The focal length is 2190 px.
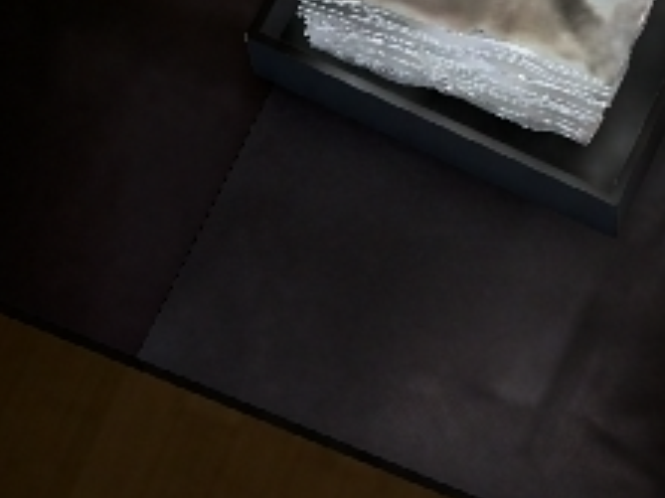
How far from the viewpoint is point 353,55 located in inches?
45.23

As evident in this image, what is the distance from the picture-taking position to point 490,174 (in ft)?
3.76

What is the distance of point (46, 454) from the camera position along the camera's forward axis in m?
1.91

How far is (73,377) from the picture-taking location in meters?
1.93

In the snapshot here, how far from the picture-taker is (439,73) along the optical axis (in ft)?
3.70

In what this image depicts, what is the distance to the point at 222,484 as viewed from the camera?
188.0 cm

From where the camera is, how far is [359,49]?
114.0 centimetres

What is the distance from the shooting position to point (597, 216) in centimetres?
112.0

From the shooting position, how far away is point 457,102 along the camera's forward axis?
1165mm
